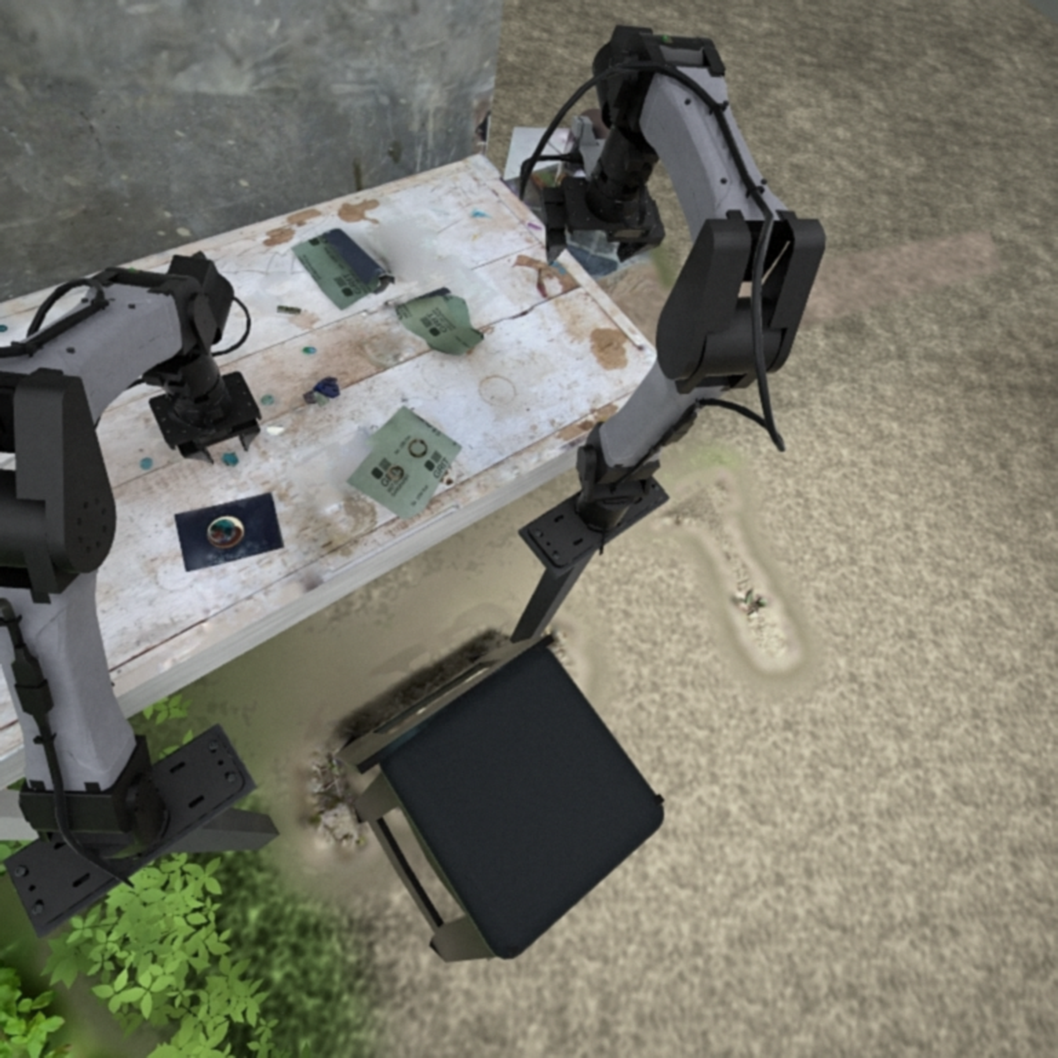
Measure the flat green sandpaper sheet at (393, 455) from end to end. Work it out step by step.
Physical span ~ 11.5 cm
Endpoints: (367, 438), (437, 485)
Span in the image = sqrt((437 - 367)**2 + (485 - 438)**2) = 84 px
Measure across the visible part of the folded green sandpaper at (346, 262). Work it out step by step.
Physical span ~ 9.2 cm
Endpoints: (319, 287), (362, 249)
Span in the image = sqrt((362 - 319)**2 + (287 - 249)**2) = 57 px
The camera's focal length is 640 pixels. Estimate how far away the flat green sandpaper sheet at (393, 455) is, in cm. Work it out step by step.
Distance from the camera = focal length * physical span / span in the image = 640 * 11.5 / 84 = 87.6 cm
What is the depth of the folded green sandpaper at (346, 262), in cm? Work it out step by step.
Distance from the camera = focal length * physical span / span in the image = 640 * 9.2 / 57 = 103.3 cm
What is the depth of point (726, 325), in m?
0.491
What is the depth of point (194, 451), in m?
0.724
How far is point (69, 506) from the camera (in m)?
0.394
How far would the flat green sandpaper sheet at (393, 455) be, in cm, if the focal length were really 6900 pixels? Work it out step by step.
Distance from the camera = focal length * physical span / span in the image = 6900 * 11.5 / 84 = 944.6 cm
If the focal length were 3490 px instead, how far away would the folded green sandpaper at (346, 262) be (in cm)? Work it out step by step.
Distance from the camera = focal length * physical span / span in the image = 3490 * 9.2 / 57 = 563.3 cm
